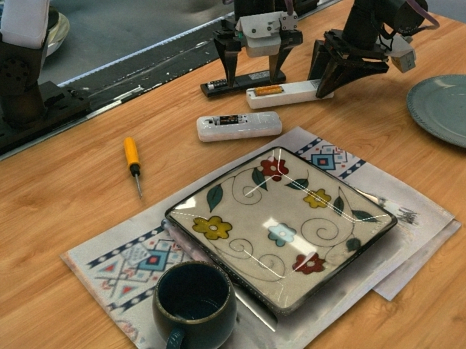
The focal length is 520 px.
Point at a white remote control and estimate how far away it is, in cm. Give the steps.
Position in the image: (262, 122)
Opposite edges: (197, 129), (281, 123)
Size in the image = √((281 − 197)² + (129 − 123)²) = 84 px
True size ≈ 13.2 cm
Distance = focal length × true size ÷ size in the image = 520 × 13.2 ÷ 84 = 81.7 cm
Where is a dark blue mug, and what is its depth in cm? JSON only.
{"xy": [199, 289], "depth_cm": 57.9}
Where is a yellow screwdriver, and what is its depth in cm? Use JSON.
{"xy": [136, 165], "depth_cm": 74.6}
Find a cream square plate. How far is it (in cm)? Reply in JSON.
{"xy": [298, 248], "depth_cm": 62.8}
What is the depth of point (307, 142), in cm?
79.7
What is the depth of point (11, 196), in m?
0.723
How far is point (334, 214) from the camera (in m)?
0.671
